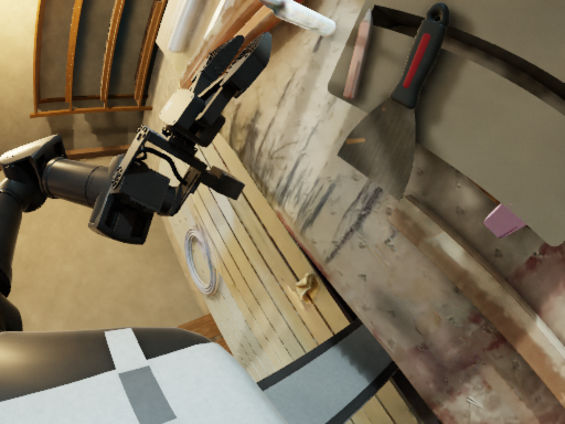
lens-to-pixel (235,0) distance: 482 millimetres
deeper object, the grey metal scraper at (377,139) vs the crumpled beige scrap at (307,278): The crumpled beige scrap
distance from camera to the pinkish pencil at (352,76): 301 millimetres
the long brown wooden plank at (515,331) z-depth: 224 millimetres
the long pale tube at (180,38) distance to camera: 754 millimetres
estimated depth of the glue bottle at (324,29): 369 millimetres
